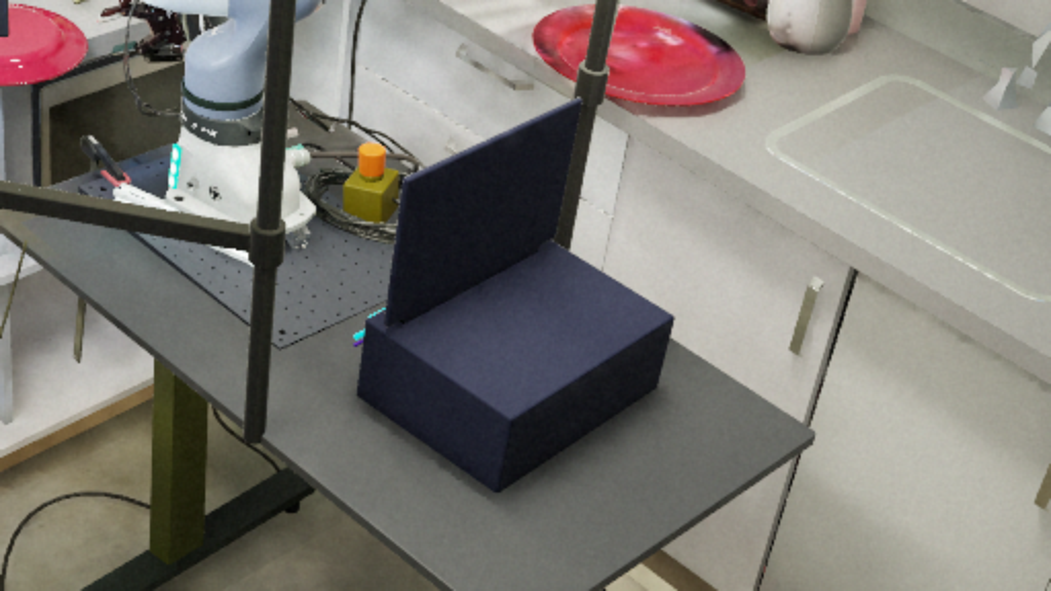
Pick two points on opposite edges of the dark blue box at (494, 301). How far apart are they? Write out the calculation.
True span ≈ 40.7 cm
Edge pixels: (431, 164), (562, 449)
Span in pixels = √((562 − 431)² + (449 − 164)²) = 314 px
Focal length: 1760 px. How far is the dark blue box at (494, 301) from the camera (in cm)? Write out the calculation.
Depth = focal length × true span ÷ span in pixels = 1760 × 40.7 ÷ 314 = 228.1 cm
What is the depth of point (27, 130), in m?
2.907
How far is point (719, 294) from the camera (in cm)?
289.5
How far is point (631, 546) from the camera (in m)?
2.127
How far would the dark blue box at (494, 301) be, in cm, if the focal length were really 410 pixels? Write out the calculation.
Depth = focal length × true span ÷ span in pixels = 410 × 40.7 ÷ 314 = 53.1 cm
